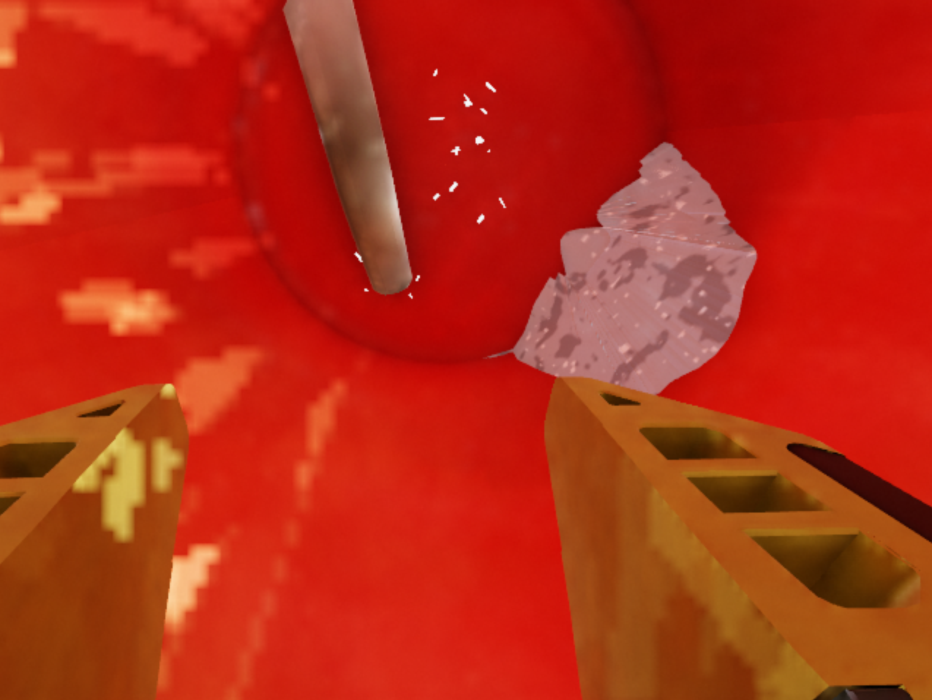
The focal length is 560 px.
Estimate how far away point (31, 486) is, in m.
0.06
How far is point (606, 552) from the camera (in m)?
0.07
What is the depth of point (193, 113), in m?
0.24
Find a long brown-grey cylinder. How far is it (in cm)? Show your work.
Pixel: (366, 153)
Edge pixels: (324, 151), (383, 134)
Apparent span = sqrt((383 - 324)^2 + (151 - 134)^2) = 61 px
Actual span: about 2.8 cm
Distance = focal length * actual span / apparent span = 560 * 2.8 / 61 = 25.7 cm
